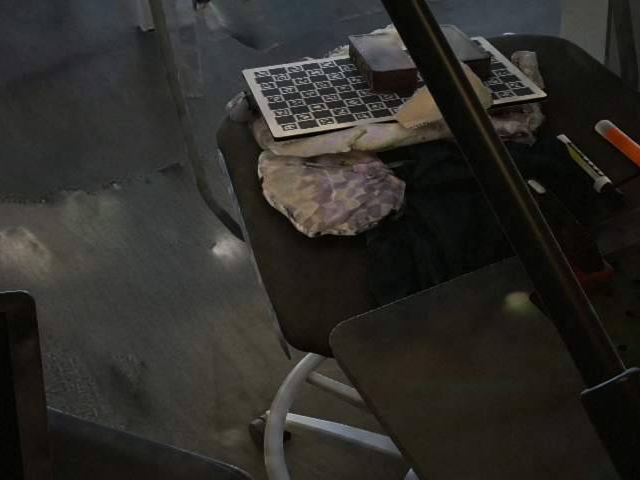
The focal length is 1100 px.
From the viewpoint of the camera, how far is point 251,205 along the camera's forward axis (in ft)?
3.712

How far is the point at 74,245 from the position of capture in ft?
7.783

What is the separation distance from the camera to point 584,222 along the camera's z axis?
1.045 metres

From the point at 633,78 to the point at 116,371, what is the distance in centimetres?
115.0

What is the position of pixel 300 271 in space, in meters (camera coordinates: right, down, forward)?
(-0.019, 0.030, 1.040)

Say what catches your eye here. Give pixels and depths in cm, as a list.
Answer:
- whiteboard eraser (401, 71): 119.7 cm
- orange marker (621, 142): 113.9 cm

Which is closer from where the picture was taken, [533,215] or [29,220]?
[533,215]

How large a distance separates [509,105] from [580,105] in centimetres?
9.8

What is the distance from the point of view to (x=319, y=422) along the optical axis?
1.728 metres

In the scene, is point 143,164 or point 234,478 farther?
point 143,164

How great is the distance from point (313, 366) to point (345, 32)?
1.572 meters

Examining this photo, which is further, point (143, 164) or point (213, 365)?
point (143, 164)

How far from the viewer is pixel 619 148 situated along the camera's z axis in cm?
114.3

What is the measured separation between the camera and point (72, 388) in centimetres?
202.6

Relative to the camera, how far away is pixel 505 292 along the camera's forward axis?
0.814 meters

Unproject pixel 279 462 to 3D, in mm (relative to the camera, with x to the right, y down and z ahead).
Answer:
(-55, 303, 1492)

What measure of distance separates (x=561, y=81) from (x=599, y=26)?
0.341m

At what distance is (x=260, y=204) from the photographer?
3.696ft
